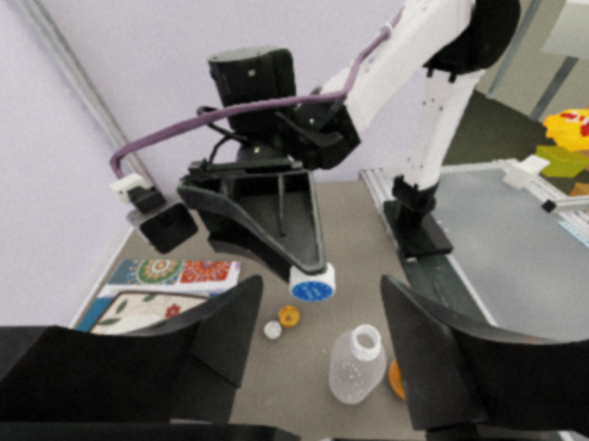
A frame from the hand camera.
> What's the spatial distance between the clear bottle at column 365, row 372 and the placemat at column 207, row 272, in inches?
17.0
> between the placemat at column 207, row 272 and the clear bottle at column 365, row 372 which is further from camera
placemat
> Depth to the bottle cap at column 302, row 285, please. Answer in inches.
5.3
> What distance separates the spot at column 206, row 316 from the camera, in inches?
3.3
> Say which is more distant from the camera: the spot at column 372, row 286 or the spot at column 9, row 368.
spot at column 372, row 286
> Compute the depth of the spot at column 532, row 290 in camera coordinates. Answer in inches.
16.5
